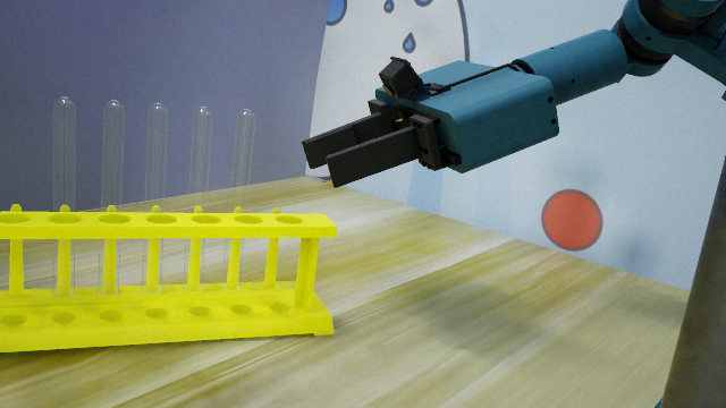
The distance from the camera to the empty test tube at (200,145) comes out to 527 millimeters.
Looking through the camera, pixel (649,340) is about 616 millimeters away.
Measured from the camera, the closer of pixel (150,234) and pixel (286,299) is pixel (150,234).
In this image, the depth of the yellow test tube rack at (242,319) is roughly 523 millimeters.
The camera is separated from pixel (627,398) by 508 millimeters.
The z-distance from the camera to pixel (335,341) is 540 millimeters.
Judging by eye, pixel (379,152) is 504 millimeters from the camera.
